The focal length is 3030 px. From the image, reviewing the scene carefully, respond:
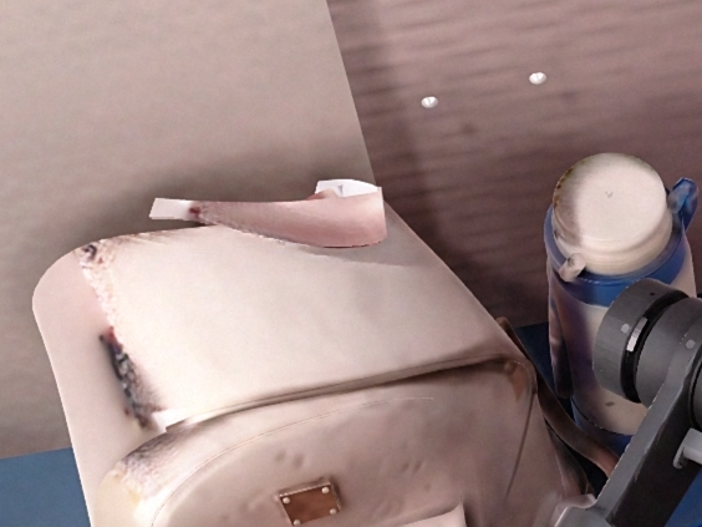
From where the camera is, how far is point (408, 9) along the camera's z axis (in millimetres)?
1543

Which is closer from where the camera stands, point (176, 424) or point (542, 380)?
point (176, 424)

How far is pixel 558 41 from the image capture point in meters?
1.574

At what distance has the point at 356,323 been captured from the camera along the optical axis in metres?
1.534

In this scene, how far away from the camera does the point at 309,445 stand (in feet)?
5.007

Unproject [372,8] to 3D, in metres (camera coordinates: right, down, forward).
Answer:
(0.011, -0.129, 1.539)

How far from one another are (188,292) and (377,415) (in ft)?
0.380

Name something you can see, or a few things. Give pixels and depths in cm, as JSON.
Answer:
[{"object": "pale pink backpack", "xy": [230, 465], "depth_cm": 152.4}]

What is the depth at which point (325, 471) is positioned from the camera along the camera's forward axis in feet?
5.042

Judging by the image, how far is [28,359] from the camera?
172.5 cm

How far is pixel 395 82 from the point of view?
1591 millimetres

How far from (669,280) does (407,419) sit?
166mm

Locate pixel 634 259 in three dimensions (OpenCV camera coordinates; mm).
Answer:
(147, -2, 1572)

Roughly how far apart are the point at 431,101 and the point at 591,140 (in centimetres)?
11.3

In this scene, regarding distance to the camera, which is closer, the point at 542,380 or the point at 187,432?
the point at 187,432

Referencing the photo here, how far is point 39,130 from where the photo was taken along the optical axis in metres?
1.561

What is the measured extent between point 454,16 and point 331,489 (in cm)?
24.9
